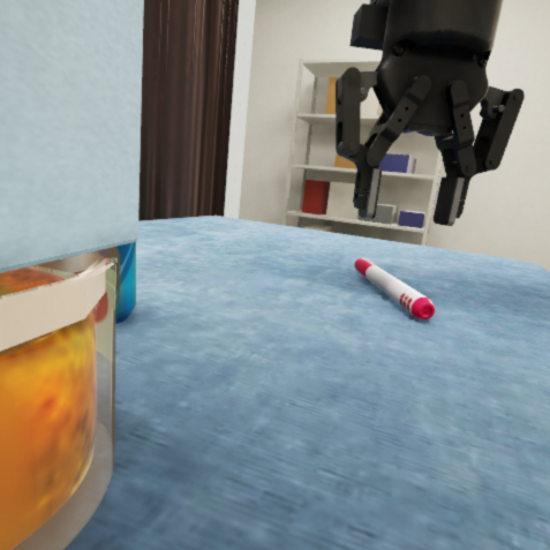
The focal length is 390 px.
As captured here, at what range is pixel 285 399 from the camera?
161 mm

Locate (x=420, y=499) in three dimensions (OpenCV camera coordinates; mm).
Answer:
(43, 66, 117)

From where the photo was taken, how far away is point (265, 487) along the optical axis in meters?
0.115

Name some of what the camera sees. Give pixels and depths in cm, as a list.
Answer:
- white marker (404,296): 29.2 cm

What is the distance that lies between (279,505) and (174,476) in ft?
0.103

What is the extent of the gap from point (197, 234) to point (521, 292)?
39.7 cm

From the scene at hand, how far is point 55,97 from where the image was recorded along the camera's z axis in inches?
2.91

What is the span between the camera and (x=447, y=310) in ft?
1.018

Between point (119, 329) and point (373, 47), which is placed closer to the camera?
point (119, 329)

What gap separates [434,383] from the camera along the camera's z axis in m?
0.189

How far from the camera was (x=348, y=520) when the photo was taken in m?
0.107

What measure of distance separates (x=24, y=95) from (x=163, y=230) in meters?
0.509

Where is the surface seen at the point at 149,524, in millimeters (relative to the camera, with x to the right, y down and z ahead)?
(-32, 63, 99)

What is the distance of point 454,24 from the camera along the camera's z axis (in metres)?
0.249

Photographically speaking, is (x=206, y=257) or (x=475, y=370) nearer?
(x=475, y=370)

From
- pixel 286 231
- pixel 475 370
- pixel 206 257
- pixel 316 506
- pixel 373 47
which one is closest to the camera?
pixel 316 506

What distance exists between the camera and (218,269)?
14.40 inches

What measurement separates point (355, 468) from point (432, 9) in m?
0.274
